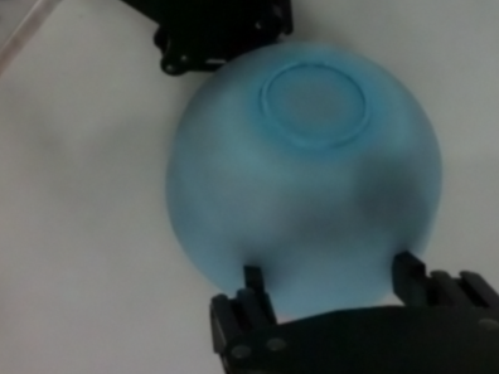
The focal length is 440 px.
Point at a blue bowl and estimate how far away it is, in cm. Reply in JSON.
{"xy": [326, 144], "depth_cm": 17.9}
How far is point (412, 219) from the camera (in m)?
0.185
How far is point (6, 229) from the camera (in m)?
0.286
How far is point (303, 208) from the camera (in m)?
0.175
